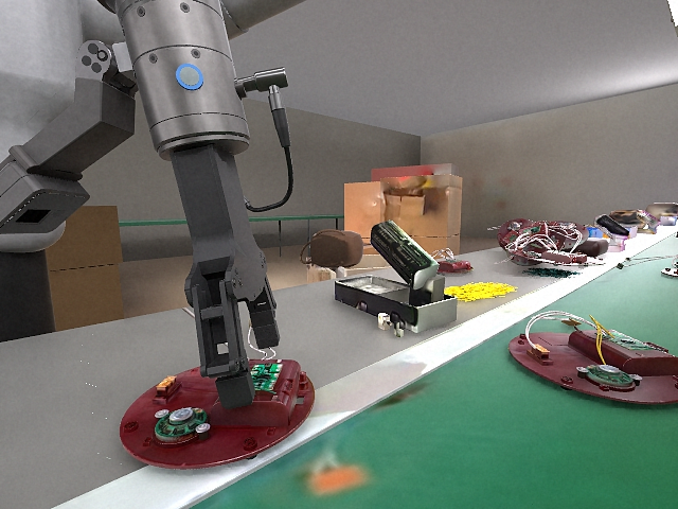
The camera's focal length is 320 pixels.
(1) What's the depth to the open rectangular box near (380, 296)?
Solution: About 0.402 meters
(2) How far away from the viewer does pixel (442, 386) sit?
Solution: About 0.257 meters
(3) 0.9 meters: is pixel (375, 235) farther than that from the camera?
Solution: No
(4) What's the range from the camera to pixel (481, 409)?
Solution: About 0.228 meters
